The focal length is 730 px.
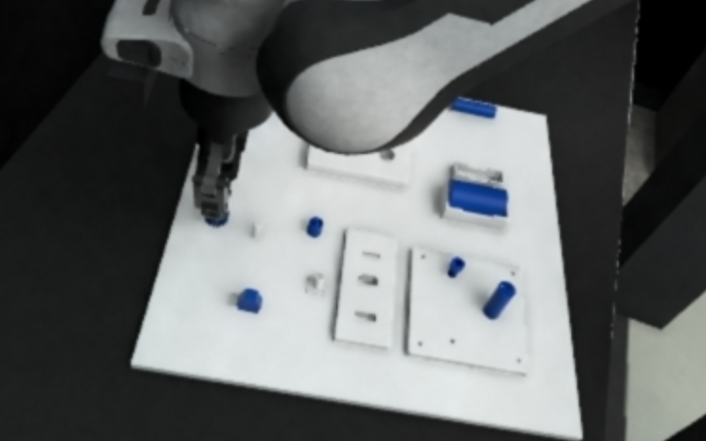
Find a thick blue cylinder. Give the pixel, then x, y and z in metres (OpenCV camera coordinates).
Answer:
[462,196], at (0.108, -0.024, 0.728)

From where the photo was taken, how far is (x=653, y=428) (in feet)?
4.06

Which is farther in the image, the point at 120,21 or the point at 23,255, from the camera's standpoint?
the point at 23,255

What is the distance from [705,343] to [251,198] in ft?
3.31

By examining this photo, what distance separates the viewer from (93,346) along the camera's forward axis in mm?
608

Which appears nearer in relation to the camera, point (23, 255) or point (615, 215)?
point (23, 255)

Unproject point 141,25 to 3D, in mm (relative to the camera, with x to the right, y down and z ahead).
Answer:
(-143, -132, 488)

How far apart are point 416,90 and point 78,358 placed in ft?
1.27

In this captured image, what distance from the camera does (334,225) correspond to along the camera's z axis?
715 millimetres

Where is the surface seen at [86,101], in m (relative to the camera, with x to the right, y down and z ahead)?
(-0.275, -0.122, 0.749)

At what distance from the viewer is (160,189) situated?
0.71 metres

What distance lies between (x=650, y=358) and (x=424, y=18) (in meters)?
1.14

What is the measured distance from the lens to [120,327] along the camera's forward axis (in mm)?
622

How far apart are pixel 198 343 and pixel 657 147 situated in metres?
1.73

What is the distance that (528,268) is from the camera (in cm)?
73.2

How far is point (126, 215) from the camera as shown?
2.241 ft

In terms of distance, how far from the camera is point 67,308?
62.2cm

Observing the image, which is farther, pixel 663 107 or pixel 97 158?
pixel 663 107
